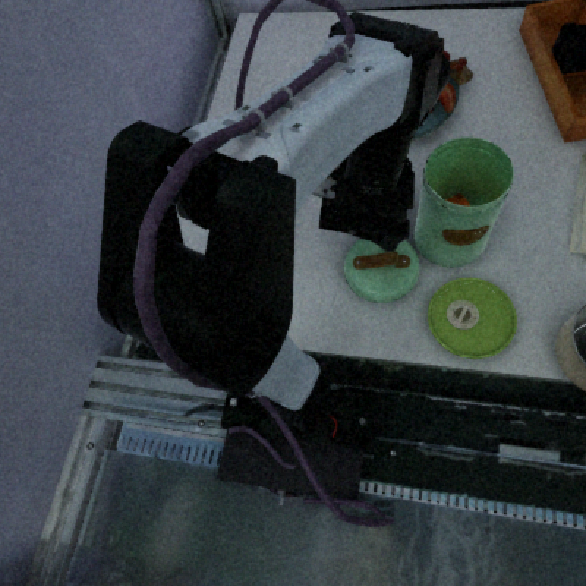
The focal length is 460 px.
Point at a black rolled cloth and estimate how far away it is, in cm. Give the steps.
Pixel: (576, 47)
Edges: (580, 25), (580, 71)
Size in pixels = 71 − 25 = 46 px
True size ≈ 7.6 cm
Depth = focal length × true size / size in pixels = 460 × 7.6 / 46 = 76.0 cm
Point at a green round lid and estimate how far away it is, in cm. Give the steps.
Pixel: (456, 320)
Edges: (427, 318), (517, 318)
Size in pixels = 517 − 427 = 90 px
True size ≈ 11.7 cm
Depth = focal length × true size / size in pixels = 460 × 11.7 / 90 = 59.8 cm
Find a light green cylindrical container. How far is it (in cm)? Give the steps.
Pixel: (469, 230)
Edges: (438, 264), (480, 137)
Size in pixels = √((480 − 438)² + (264 − 137)²) = 134 px
True size ≈ 18.1 cm
Depth = focal length × true size / size in pixels = 460 × 18.1 / 134 = 62.1 cm
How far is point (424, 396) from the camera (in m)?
0.605
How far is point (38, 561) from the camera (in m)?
0.589
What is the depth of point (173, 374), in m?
0.675
